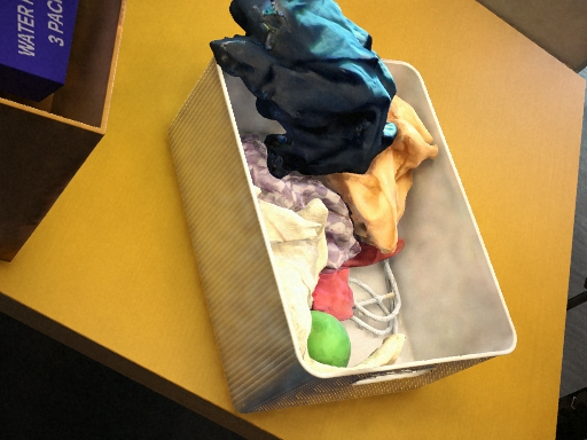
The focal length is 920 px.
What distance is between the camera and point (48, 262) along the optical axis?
37.54 inches

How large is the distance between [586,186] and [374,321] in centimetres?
186.3

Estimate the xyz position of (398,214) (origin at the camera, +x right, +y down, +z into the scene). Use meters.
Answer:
(0.127, -0.006, 1.123)

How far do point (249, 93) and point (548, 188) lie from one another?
58.4cm

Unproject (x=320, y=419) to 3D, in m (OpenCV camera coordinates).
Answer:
(0.030, 0.224, 1.037)

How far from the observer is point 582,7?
155.7cm

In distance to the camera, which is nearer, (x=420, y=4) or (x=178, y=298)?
(x=178, y=298)

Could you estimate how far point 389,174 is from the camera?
1099mm

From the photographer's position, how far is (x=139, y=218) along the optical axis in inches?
40.77

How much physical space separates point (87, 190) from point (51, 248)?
0.09 m

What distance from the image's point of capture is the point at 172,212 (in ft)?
3.49

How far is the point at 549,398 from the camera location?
124.0 cm

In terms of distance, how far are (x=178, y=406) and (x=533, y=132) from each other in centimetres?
83.8

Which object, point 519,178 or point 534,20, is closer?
point 519,178

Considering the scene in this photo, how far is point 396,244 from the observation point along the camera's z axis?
3.638 ft

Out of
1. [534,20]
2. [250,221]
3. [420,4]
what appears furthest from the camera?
[534,20]

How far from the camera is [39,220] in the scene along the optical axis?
853 millimetres
